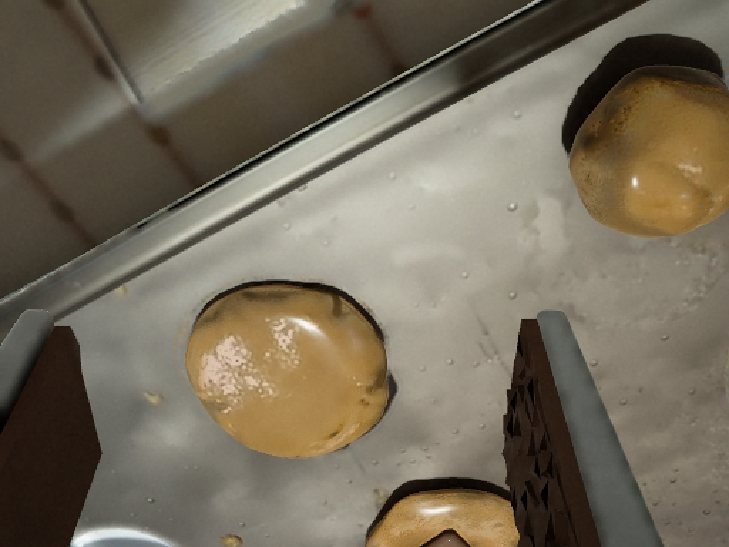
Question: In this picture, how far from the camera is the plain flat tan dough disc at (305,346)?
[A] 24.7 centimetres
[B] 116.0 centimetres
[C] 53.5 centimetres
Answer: [A] 24.7 centimetres

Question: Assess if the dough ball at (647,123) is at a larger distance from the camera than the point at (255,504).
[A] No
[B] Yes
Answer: [A] No

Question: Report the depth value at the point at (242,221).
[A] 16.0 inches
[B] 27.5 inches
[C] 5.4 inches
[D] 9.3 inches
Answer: [D] 9.3 inches

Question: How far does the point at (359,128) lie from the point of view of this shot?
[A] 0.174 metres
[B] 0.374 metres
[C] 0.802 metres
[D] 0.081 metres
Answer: [A] 0.174 metres

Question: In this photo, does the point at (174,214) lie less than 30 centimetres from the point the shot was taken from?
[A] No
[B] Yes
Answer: [B] Yes

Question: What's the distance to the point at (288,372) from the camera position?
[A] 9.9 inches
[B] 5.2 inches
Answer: [A] 9.9 inches

